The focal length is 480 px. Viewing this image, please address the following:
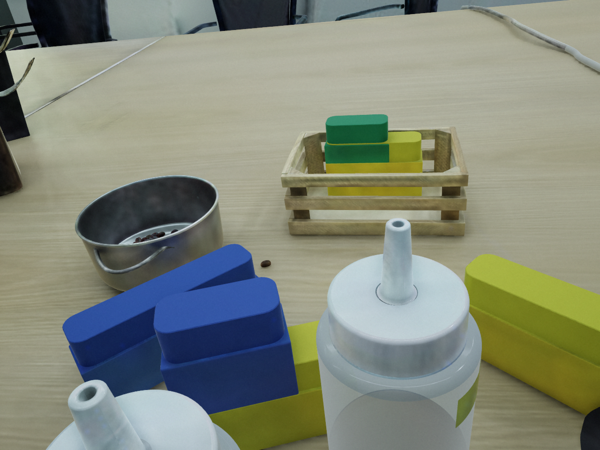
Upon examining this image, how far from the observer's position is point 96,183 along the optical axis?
1.994 ft

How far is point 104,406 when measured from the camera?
0.088 metres

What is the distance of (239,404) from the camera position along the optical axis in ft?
0.815

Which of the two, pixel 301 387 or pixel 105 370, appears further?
pixel 105 370

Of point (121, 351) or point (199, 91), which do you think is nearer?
point (121, 351)

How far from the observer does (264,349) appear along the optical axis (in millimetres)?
233

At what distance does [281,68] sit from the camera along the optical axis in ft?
3.316

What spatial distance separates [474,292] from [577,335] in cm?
5.8

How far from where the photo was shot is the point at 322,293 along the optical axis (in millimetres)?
379

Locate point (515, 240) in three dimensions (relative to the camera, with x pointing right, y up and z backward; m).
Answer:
(0.183, -0.013, -0.412)

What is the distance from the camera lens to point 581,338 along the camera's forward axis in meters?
0.249

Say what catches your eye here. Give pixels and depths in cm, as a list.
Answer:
- green toy block (363,127): 45.9 cm
- wooden basket (322,210): 48.1 cm
- blue toy block (216,356): 23.0 cm
- cord (559,46): 90.2 cm

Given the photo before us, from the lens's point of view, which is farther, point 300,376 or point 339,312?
point 300,376

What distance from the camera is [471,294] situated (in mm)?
292

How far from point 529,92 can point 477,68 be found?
162 millimetres

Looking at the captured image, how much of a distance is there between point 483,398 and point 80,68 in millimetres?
1261

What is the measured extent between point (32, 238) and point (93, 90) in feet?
2.011

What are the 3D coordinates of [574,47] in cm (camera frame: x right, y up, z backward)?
(52.1, 33.7, -91.8)
